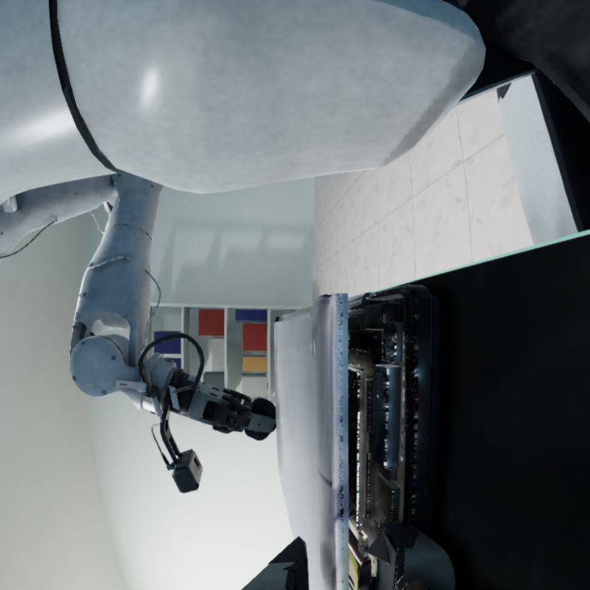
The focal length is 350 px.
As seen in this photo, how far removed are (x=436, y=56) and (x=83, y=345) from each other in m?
0.450

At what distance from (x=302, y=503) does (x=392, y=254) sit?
1.811 metres

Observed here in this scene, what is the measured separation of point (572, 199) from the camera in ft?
1.329

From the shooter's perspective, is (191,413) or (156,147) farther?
(191,413)

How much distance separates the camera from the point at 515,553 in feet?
0.214

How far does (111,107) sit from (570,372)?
0.600 ft

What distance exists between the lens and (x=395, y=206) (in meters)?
1.856

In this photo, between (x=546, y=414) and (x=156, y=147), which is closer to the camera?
(x=546, y=414)

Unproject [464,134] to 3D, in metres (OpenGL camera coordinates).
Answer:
(0.661, 0.661, -1.200)

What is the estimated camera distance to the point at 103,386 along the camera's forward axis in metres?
0.386

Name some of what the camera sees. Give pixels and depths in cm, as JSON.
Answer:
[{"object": "laptop back cover", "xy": [304, 408], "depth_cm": 16.9}]

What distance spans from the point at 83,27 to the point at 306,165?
0.472 ft

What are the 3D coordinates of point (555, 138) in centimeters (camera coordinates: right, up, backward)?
(41.0, 26.4, -42.0)

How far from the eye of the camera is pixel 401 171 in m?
1.783

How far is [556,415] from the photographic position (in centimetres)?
6.3

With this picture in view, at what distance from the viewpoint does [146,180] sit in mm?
513

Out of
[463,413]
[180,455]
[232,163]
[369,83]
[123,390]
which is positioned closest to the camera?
[463,413]

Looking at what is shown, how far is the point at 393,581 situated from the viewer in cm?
9.2
